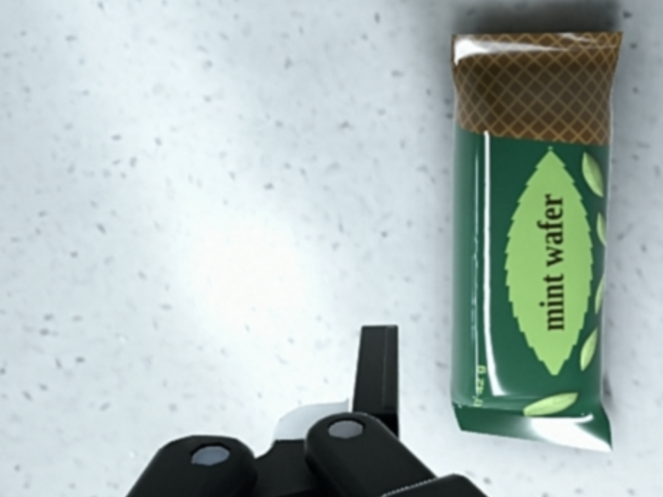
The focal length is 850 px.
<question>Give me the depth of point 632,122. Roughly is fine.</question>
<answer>Around 0.24 meters.</answer>
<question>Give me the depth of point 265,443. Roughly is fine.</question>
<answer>Around 0.28 meters.</answer>
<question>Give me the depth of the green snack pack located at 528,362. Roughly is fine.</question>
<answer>Around 0.24 meters.</answer>
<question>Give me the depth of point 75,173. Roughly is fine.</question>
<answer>Around 0.26 meters.</answer>
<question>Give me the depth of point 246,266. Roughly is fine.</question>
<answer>Around 0.26 meters.</answer>
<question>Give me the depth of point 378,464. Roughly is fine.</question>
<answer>Around 0.11 meters.</answer>
